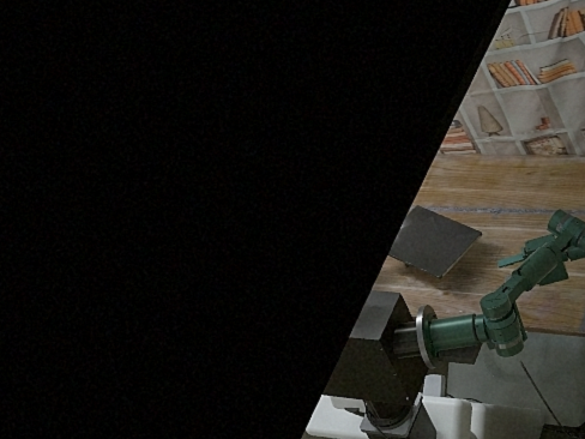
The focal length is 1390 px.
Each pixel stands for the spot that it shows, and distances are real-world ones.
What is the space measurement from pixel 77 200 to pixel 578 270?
6.730 ft

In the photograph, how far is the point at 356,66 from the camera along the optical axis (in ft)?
8.859

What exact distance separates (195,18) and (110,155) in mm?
431

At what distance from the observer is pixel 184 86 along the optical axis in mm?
2880

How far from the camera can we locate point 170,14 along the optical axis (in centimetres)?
310.9

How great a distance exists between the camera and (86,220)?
2.677 m

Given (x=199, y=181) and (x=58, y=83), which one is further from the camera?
(x=58, y=83)

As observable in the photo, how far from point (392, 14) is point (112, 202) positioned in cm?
67.0

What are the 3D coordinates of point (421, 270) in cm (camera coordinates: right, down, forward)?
(40.6, 16.1, 439.9)

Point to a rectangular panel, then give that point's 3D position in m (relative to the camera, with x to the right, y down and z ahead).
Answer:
(429,236), at (0.441, 0.056, 4.481)

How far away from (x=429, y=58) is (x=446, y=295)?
1906 millimetres

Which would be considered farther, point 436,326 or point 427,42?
point 436,326

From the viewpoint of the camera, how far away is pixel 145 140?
109.94 inches

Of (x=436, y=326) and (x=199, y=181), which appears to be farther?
(x=436, y=326)

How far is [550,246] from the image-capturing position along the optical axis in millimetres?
3652

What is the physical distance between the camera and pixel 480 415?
4.587 m

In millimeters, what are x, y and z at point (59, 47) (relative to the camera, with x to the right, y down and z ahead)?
(-536, -395, 3196)

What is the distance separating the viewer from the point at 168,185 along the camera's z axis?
265.7cm
